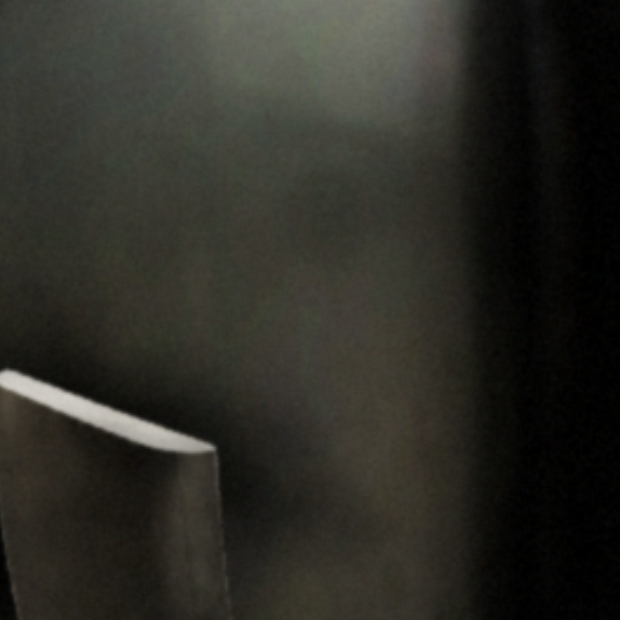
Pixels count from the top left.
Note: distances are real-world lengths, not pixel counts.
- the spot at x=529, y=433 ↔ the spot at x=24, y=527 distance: 0.094 meters
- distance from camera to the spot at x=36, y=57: 0.087 meters
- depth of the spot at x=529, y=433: 0.114 meters
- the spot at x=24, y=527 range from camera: 0.067 meters
